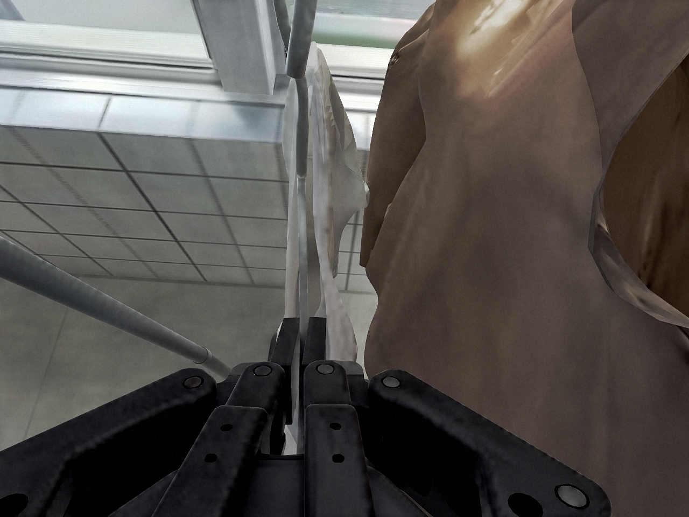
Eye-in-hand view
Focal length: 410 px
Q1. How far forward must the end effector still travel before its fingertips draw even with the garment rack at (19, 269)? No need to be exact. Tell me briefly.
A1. Approx. 11 cm.

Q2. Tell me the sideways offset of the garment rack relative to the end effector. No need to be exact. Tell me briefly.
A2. 19 cm to the left, more or less.

